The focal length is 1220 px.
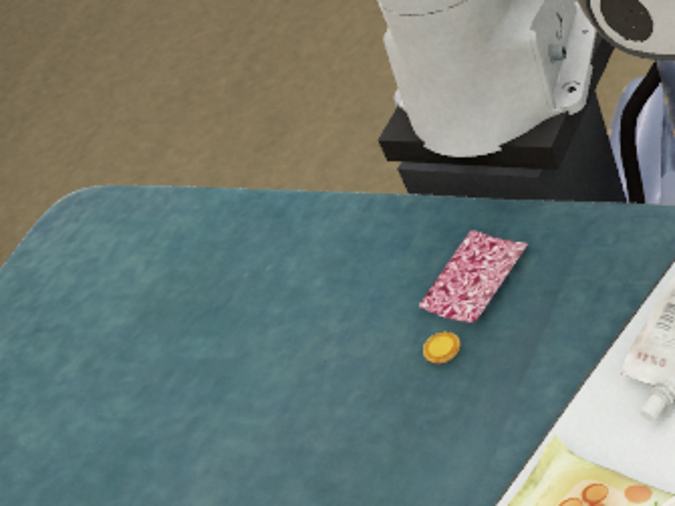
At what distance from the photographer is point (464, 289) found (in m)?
0.965

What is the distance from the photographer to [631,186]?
44.54 inches

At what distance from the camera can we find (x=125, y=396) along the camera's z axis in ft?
3.376

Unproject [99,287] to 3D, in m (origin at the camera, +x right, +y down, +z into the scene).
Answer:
(-0.220, 0.032, 1.144)

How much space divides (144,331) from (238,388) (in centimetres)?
13.4

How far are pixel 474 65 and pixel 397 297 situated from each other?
0.656 feet

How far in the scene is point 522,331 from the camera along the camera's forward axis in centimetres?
91.4

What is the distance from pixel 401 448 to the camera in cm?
88.1

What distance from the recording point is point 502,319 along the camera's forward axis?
930 millimetres

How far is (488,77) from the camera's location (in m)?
1.003

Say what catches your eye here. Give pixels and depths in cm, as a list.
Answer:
- pink packet [470, 291]: 96.1 cm

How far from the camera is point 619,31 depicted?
0.631 metres

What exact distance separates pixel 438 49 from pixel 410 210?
0.147 metres

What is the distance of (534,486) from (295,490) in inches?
7.42

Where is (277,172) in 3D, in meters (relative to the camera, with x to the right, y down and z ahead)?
(-0.119, -0.161, 2.446)
